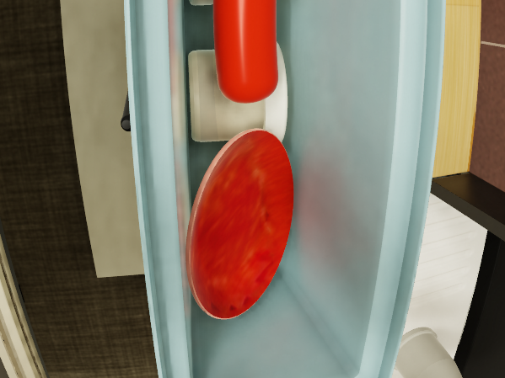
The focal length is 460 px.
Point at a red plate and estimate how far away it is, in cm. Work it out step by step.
Location: (254, 194)
Edge pixels: (216, 318), (263, 129)
Size in pixels = √((263 − 216)² + (318 − 129)²) = 195 px
Actual size ≈ 9.3 cm
Depth = focal length × actual size / size in pixels = 460 × 9.3 / 195 = 21.9 cm
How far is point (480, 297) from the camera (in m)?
0.355
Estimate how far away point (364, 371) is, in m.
0.188
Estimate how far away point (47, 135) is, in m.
0.983
